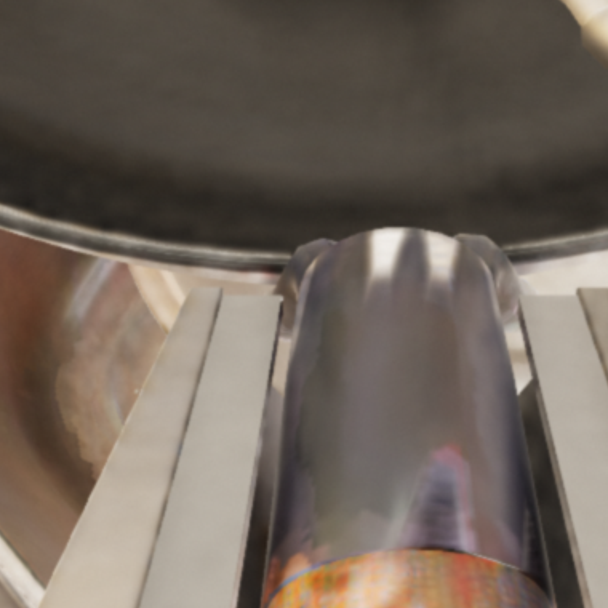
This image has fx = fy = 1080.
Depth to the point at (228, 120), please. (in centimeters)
25.8

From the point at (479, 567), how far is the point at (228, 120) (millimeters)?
178

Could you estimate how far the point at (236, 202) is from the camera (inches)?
9.1

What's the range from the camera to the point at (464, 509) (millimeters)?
100

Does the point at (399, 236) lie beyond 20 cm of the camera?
no

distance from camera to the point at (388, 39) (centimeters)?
27.8

